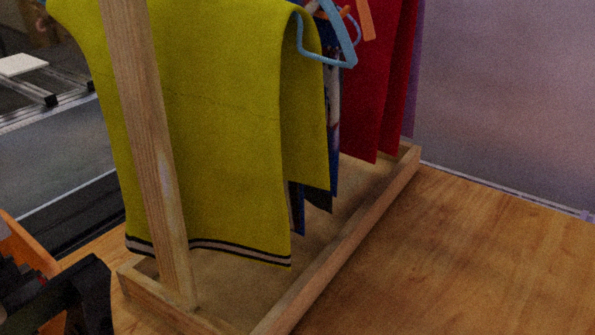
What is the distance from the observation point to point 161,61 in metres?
0.46

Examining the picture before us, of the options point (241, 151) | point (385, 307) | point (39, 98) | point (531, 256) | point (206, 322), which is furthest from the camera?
point (39, 98)

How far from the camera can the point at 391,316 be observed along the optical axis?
2.027 feet

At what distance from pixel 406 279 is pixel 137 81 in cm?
46.5

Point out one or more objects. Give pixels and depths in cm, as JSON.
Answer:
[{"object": "light blue hanger", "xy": [350, 52], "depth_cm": 35.9}, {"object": "orange hanger", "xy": [368, 32], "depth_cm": 41.6}]

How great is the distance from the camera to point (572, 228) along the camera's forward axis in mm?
756

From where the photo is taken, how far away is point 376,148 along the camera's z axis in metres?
0.72

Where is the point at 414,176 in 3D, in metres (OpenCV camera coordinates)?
(0.228, 0.017, 0.894)

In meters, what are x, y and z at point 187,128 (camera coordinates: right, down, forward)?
(-0.115, -0.041, 0.479)

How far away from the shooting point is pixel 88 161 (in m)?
0.97

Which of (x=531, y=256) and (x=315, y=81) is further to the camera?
(x=531, y=256)

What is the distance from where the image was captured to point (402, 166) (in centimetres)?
83.0

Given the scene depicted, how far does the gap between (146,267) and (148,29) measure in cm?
38.2

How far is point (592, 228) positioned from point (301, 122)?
0.58 meters

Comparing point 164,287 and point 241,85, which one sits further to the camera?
point 164,287

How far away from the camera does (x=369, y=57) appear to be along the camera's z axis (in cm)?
65.8

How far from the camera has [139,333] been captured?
60.6cm

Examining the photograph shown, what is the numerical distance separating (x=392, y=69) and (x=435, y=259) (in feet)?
0.98
